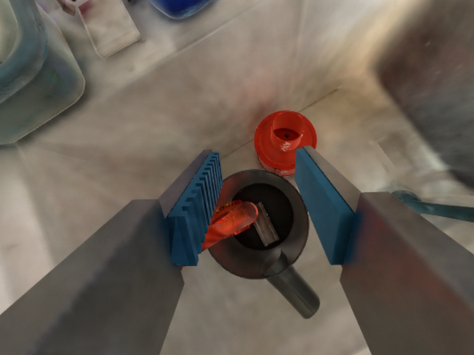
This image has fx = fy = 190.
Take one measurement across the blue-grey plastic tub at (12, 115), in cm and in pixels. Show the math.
Physical size ≈ 12.0 cm
Edge pixels: (1, 143), (55, 23)
Apparent size = √((55 - 1)² + (143 - 23)²) = 132 px
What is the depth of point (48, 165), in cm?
19.2
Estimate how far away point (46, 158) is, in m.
0.19
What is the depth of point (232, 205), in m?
0.28
